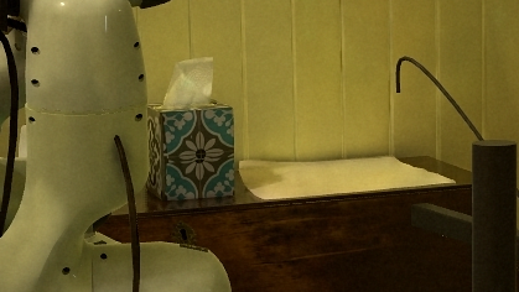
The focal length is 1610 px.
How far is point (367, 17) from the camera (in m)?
2.628
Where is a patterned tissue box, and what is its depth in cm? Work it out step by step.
Location: (206, 136)
Edges: (190, 59), (190, 199)
Size in the image = 199 - 59 = 140 px
Actual size ≈ 21.1 cm
Depth = focal length * actual size / size in the image = 1610 * 21.1 / 140 = 242.7 cm
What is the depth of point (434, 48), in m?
2.678
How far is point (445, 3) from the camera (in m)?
2.671
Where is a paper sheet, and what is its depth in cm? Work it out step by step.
Location: (348, 177)
Edges: (243, 180), (438, 173)
Size in the image = sqrt((438 - 243)^2 + (180 - 173)^2) = 195 px
Actual size ≈ 30.2 cm
Depth = focal length * actual size / size in the image = 1610 * 30.2 / 195 = 249.3 cm
